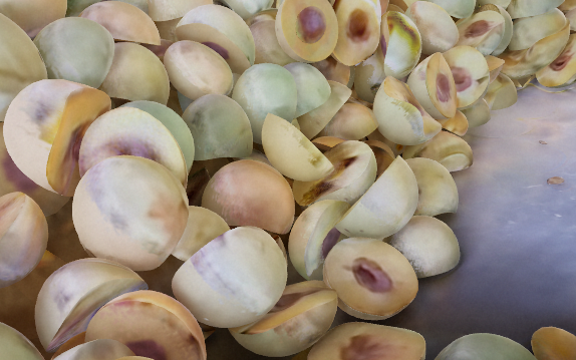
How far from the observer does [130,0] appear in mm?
422

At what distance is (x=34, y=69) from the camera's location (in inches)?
12.33

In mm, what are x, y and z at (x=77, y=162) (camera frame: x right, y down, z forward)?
(-130, -9, 308)

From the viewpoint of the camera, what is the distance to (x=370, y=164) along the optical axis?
372 mm

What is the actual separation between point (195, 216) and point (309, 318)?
0.09 m

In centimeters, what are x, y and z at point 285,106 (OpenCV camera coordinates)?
(-0.2, -5.7, 41.5)

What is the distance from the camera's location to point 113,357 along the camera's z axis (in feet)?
0.73

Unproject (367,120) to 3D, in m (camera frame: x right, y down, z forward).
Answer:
(0.075, -0.052, 0.470)

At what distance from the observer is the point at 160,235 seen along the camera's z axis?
260mm

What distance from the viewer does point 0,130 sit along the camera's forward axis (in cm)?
31.6

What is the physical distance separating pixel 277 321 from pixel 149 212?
0.09 metres

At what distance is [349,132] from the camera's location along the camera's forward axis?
0.46 metres

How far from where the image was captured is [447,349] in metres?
0.26

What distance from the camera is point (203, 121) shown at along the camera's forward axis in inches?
14.88
